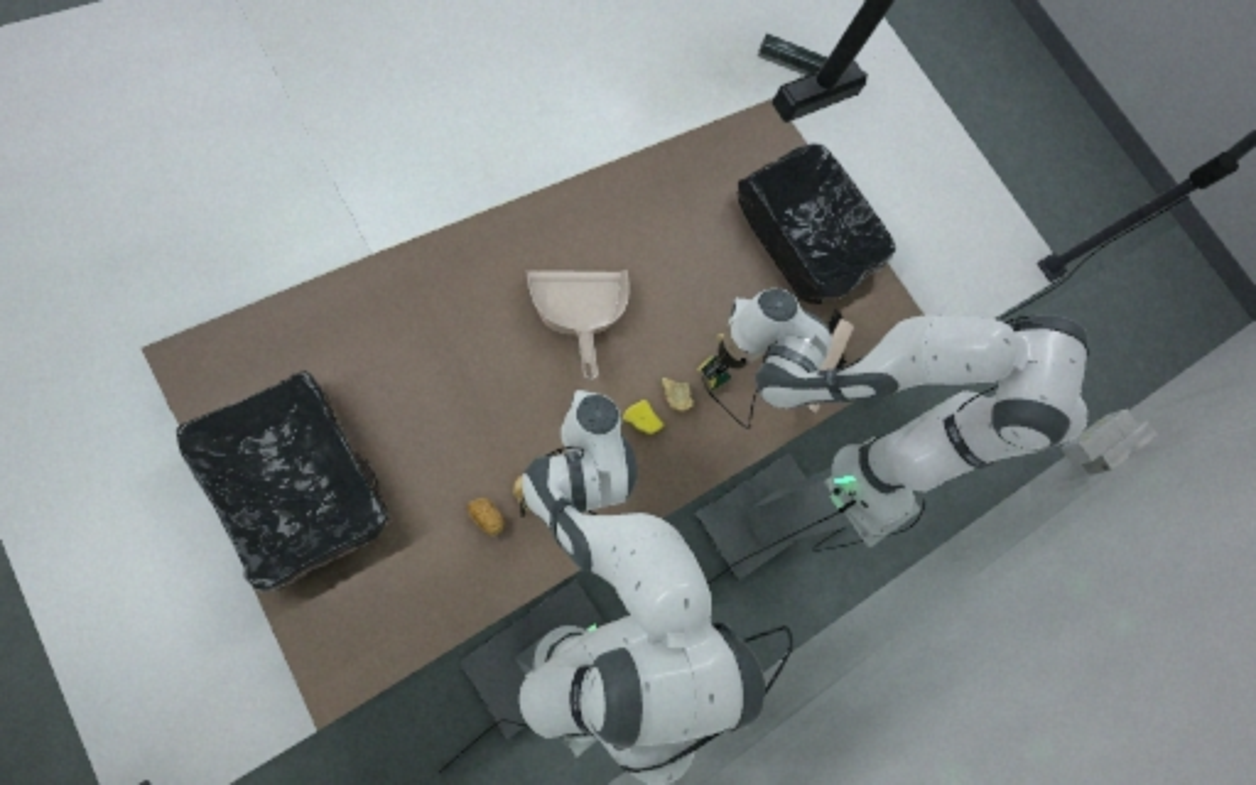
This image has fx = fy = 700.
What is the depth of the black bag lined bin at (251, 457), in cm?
127.3
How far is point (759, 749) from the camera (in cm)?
163.2
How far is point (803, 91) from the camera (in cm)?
68.1
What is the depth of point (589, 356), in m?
1.46
